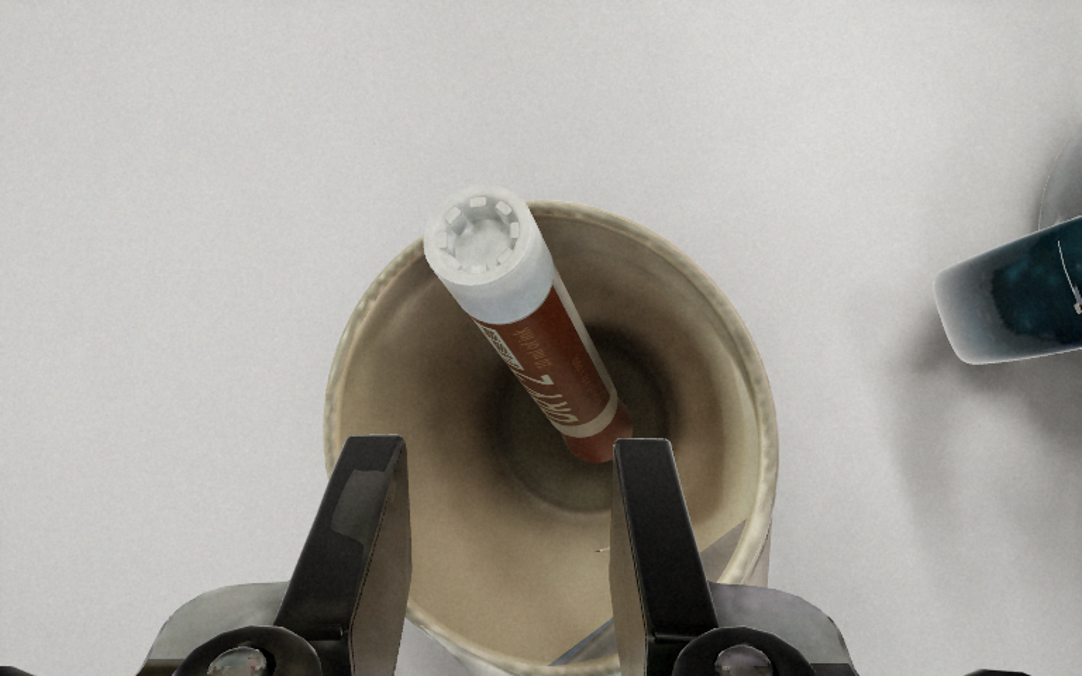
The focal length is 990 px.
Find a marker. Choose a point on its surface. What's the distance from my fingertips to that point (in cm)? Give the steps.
Where the fingertips would meet: at (509, 500), depth ≈ 12.7 cm
Marker: at (489, 266), depth ≈ 16.2 cm
Ahead = object depth - fingertip depth = 16.2 - 12.7 = 3.5 cm
Right of the fingertips ≈ -0.4 cm
Down from the fingertips ≈ -3.2 cm
Distance = √(ahead² + right² + down²) = √(3.5² + (-0.4)² + (-3.2)²) = 4.8 cm
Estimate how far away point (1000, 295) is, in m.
0.202
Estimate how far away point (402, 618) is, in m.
0.119
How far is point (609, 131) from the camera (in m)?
0.278
